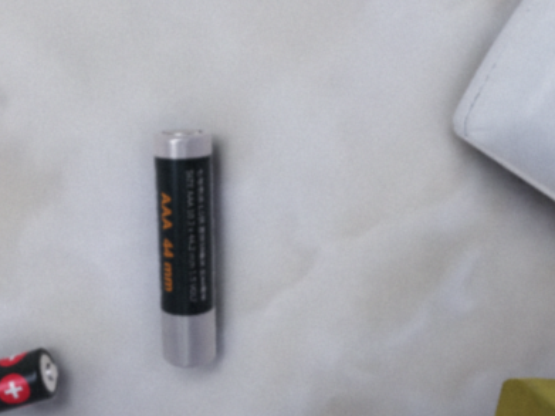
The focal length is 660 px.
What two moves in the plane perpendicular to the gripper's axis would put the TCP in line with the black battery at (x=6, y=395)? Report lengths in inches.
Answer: The gripper should go 1.5 inches left and 0.8 inches down.
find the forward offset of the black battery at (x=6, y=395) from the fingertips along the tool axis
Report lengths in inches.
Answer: Something like 0.9 inches.
